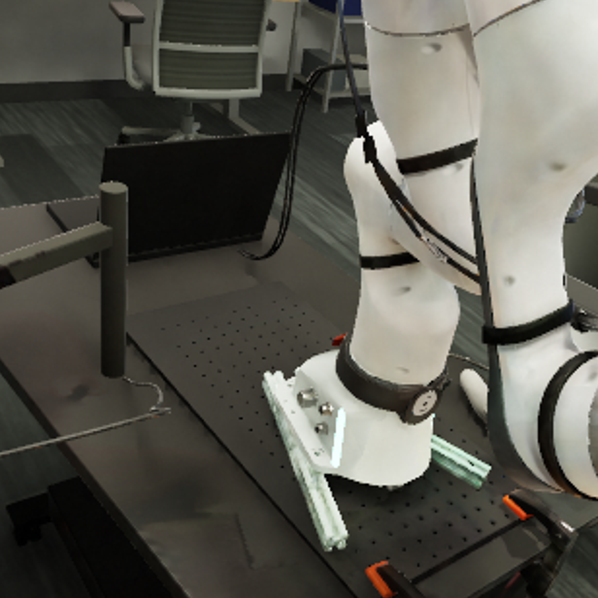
Between the surface at (x=284, y=247) and the surface at (x=251, y=430), which is further from where the shot was taken?
1: the surface at (x=251, y=430)
2: the surface at (x=284, y=247)
2
Please tell me the depth of the surface at (x=564, y=4) as seen from the camera.
1: 40.3 cm
2: 77.3 cm
1
Let me know the depth of the surface at (x=579, y=32).
1: 18.0 cm
2: 40.2 cm
3: 26.9 cm
4: 12.1 cm
2
Which is more close to camera, the surface at (x=200, y=428) or the surface at (x=329, y=274)?
1: the surface at (x=200, y=428)
2: the surface at (x=329, y=274)
1
What's the distance from my viewpoint to the surface at (x=169, y=377)?
1: 60.5 cm
2: 108.3 cm
2
